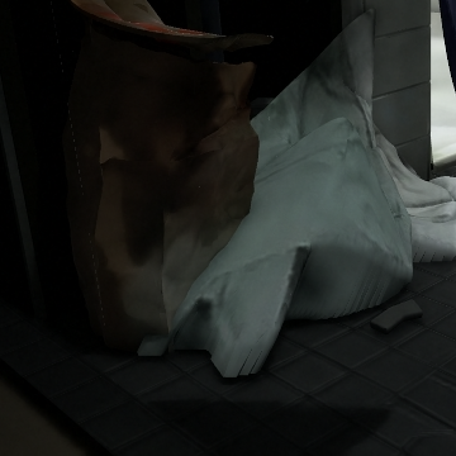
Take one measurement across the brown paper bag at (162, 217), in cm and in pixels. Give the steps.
True span ≈ 27.3 cm
Edge pixels: (158, 335), (170, 26)
Span in the image = √((170 - 158)² + (335 - 26)²) = 309 px
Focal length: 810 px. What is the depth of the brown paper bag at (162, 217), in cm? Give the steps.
Distance = focal length · true span / span in the image = 810 · 27.3 / 309 = 71.6 cm
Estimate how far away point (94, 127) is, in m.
0.73
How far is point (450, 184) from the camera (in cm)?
101.8
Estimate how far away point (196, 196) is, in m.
0.73
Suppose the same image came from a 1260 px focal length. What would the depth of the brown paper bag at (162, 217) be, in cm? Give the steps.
Distance = focal length · true span / span in the image = 1260 · 27.3 / 309 = 111.3 cm
